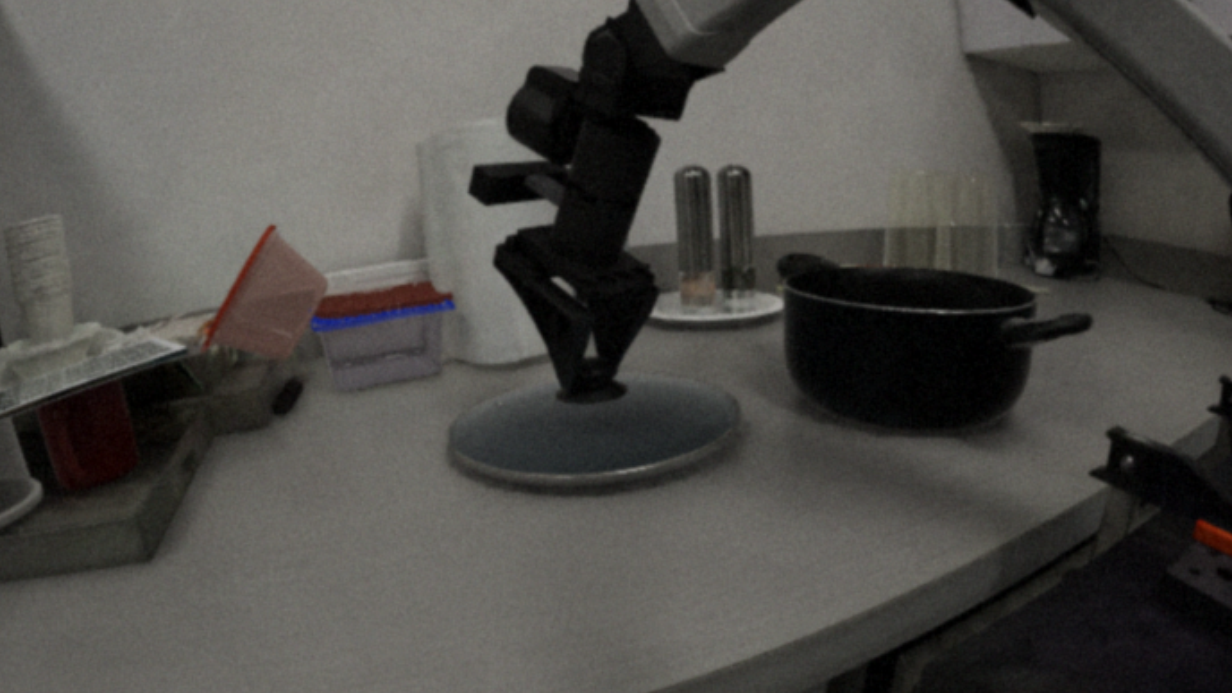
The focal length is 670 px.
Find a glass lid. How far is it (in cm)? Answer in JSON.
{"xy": [591, 432], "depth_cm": 48.5}
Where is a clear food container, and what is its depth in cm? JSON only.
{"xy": [373, 344], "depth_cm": 73.3}
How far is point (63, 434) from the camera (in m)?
0.462
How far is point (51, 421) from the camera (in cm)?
48.2
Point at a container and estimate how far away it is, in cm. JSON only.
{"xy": [391, 278], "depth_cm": 89.0}
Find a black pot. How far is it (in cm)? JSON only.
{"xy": [890, 333], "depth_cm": 46.1}
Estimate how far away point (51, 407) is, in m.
0.478
